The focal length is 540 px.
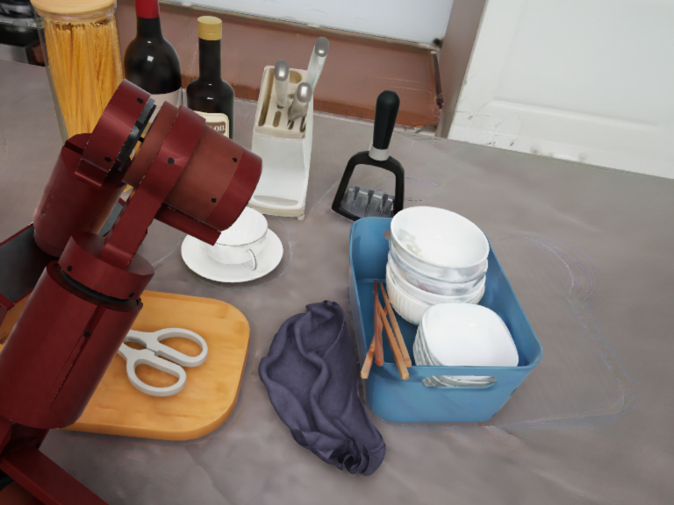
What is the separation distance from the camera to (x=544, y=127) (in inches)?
55.84

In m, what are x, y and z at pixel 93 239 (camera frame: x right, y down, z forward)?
(-0.165, -0.009, 0.363)

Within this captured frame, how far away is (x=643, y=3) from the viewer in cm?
121.6

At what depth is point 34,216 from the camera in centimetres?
40.0

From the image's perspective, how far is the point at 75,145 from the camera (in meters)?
0.360

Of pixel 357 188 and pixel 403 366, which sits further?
pixel 357 188

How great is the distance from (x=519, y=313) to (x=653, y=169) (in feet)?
3.726

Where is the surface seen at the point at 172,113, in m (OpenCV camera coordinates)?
(-0.102, -0.087, 0.334)

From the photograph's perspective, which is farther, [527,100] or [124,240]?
[527,100]

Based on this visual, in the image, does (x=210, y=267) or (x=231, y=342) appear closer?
(x=231, y=342)

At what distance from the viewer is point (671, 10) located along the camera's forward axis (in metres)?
1.219

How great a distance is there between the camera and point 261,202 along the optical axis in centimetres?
81.9

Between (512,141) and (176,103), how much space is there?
1.002 meters

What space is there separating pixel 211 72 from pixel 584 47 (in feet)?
3.247

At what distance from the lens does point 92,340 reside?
342 millimetres

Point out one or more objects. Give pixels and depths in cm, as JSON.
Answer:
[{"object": "white bowl", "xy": [439, 236], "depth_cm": 67.8}, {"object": "grey handled kitchen knife", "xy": [313, 72], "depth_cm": 64.9}, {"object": "black kitchen utensil", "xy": [362, 207], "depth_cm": 83.6}, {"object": "dark navy cloth", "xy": [308, 394], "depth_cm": 57.9}, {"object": "kitchen shears", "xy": [155, 346], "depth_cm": 57.1}]

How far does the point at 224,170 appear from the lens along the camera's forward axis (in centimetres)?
34.2

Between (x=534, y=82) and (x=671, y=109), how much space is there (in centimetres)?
35.3
